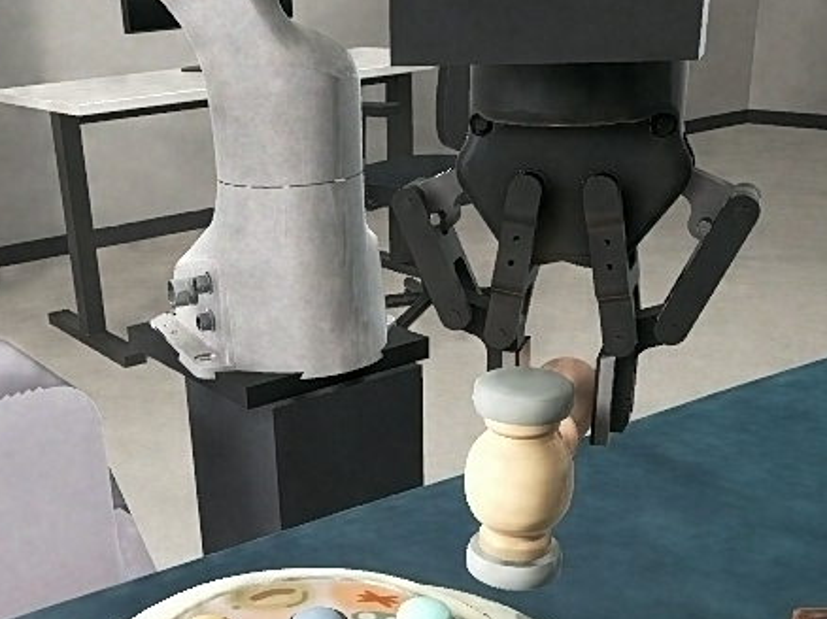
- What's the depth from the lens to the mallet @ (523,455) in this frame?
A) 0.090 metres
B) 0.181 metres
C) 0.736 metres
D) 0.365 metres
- D
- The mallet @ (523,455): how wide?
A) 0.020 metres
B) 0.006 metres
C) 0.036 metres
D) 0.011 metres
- C
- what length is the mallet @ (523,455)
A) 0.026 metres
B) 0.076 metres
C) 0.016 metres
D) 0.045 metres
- B
